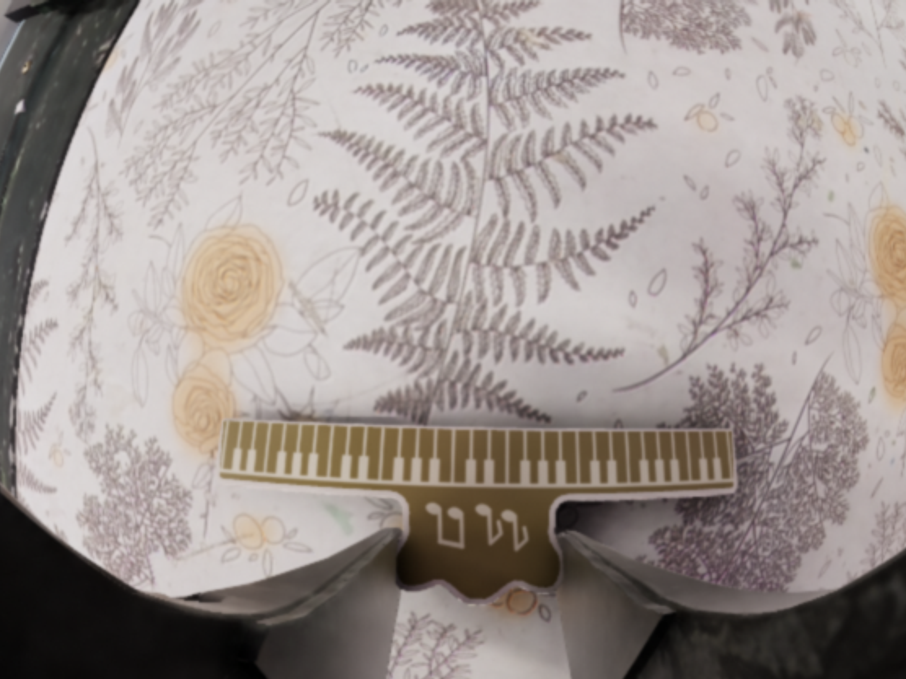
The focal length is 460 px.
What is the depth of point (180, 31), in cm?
11.8
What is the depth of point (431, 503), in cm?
11.4
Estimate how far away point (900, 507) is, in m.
0.13
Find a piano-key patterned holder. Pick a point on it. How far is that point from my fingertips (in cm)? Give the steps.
Where the fingertips would meet: at (478, 525), depth ≈ 11.7 cm
Piano-key patterned holder: at (473, 477), depth ≈ 11.6 cm
Ahead = object depth − fingertip depth = 11.6 − 11.7 = -0.1 cm
Right of the fingertips ≈ -0.1 cm
Down from the fingertips ≈ -1.3 cm
Straight-line distance = √(ahead² + right² + down²) = √((-0.1)² + (-0.1)² + (-1.3)²) = 1.3 cm
